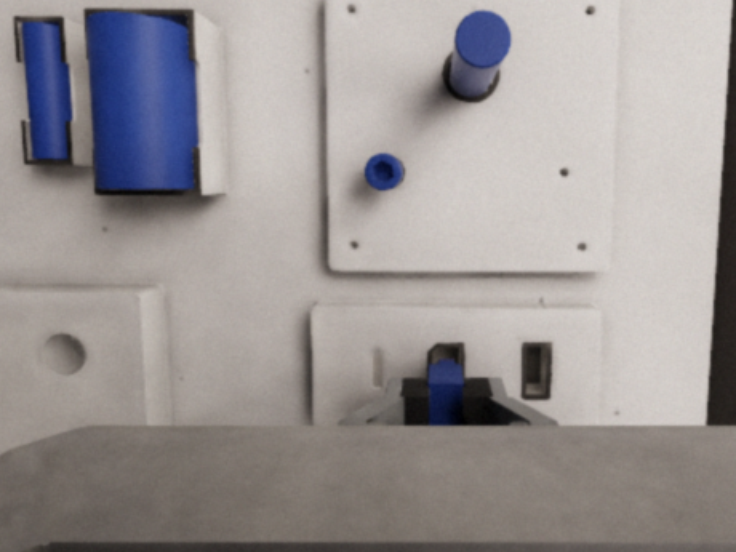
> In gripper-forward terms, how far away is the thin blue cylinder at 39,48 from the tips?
1.1 cm.
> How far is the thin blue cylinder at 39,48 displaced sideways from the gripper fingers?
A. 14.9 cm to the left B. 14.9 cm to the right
A.
